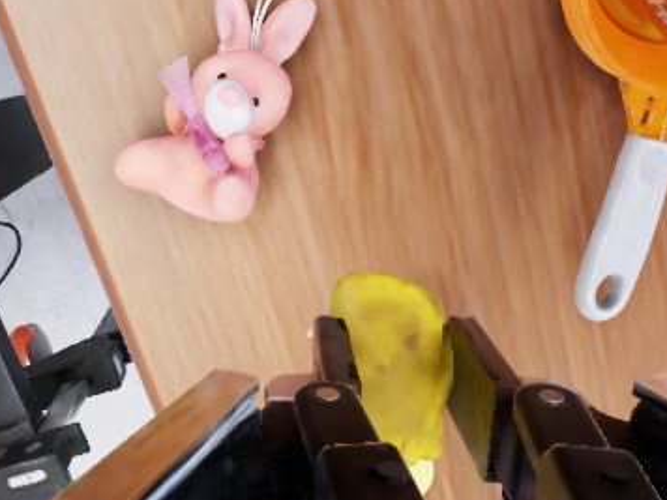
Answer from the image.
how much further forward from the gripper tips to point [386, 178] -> approx. 107 mm
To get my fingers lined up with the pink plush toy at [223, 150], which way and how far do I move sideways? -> 47 mm to the left
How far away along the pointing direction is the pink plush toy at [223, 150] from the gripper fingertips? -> approx. 78 mm
